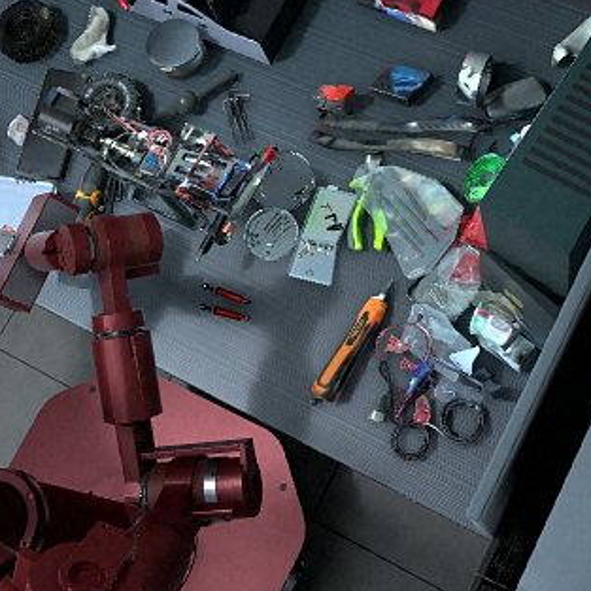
(1) What width must the gripper clear to close on the translucent plastic bags at (416, 227)? Reply in plain English.
Solution: Measured across, the translucent plastic bags at (416, 227) comes to 0.10 m.
(2) Give me the longest visible dimension of the translucent plastic bags at (416, 227). Reply in plain English.
Solution: At full length, the translucent plastic bags at (416, 227) measures close to 0.14 m.
